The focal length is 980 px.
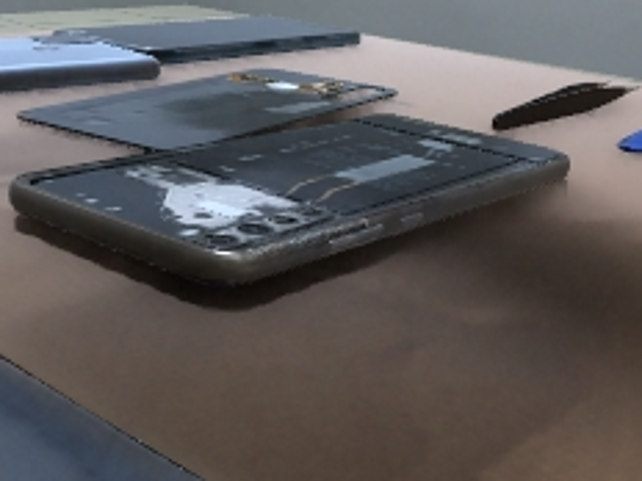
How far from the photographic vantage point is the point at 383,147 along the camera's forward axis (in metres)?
0.295

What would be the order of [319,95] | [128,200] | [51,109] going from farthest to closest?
[319,95]
[51,109]
[128,200]

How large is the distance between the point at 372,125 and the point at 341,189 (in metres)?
0.081

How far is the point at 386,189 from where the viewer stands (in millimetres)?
252

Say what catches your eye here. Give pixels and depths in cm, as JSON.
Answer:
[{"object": "black phone", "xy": [139, 37], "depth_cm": 48.0}, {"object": "dark metal tweezers", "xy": [540, 111], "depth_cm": 38.5}, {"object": "black opened smartphone", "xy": [438, 172], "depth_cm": 27.2}, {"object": "dark grey phone back cover", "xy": [217, 100], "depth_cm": 37.2}]

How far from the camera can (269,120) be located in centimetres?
34.6

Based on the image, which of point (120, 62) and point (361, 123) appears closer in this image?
point (361, 123)

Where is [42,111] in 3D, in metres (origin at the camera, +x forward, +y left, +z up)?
(0.333, 0.096, 0.044)

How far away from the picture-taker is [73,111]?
33.7 cm

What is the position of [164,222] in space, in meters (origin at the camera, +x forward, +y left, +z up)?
(0.213, 0.034, 0.004)

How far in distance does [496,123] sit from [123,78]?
0.153 meters

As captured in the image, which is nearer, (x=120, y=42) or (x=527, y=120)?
(x=527, y=120)

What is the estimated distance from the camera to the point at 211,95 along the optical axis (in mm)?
382

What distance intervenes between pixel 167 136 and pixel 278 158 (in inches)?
2.15

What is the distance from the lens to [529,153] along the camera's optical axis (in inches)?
11.86

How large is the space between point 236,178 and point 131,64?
0.572ft

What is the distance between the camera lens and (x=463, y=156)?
0.292 metres

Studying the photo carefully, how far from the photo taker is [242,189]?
0.795 ft
